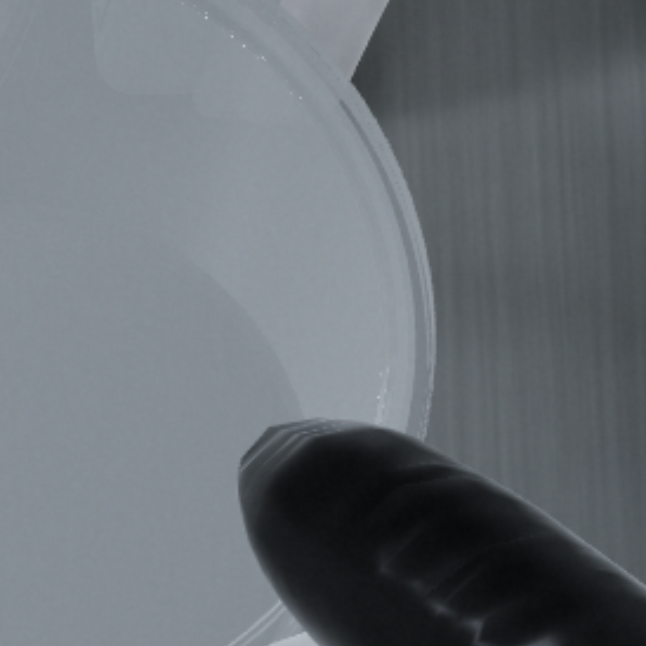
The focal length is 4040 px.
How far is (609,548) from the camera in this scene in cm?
72.2

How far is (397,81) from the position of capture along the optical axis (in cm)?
75.1

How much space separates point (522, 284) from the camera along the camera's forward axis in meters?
0.738

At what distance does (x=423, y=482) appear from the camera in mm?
424

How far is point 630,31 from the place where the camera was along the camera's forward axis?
75.5 centimetres

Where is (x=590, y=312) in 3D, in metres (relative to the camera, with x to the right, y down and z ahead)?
(0.049, -0.002, 0.737)

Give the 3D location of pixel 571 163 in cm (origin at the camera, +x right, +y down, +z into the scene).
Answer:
(4.6, -2.9, 74.6)

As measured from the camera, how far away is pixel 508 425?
729mm

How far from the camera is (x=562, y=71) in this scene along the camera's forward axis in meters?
0.752

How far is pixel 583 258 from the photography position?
2.428ft

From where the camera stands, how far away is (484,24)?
2.477 feet

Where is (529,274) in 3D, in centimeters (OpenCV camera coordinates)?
(3.8, -0.9, 73.9)
